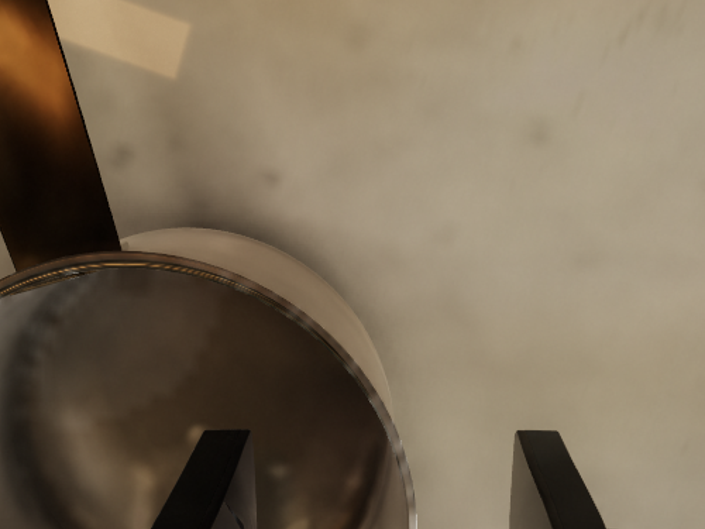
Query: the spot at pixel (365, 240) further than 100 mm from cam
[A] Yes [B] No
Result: A
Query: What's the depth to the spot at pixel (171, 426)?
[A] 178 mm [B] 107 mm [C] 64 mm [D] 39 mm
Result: A
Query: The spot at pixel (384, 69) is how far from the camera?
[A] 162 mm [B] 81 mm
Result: A
